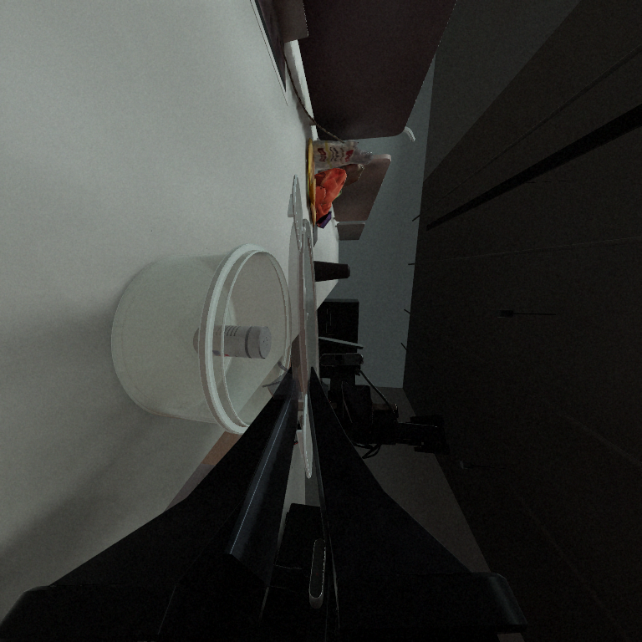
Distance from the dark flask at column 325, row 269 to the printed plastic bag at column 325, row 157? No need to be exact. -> Approximately 0.42 m
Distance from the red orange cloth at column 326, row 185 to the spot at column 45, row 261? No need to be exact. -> Approximately 0.88 m
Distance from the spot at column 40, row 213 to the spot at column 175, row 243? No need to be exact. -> Approximately 0.08 m
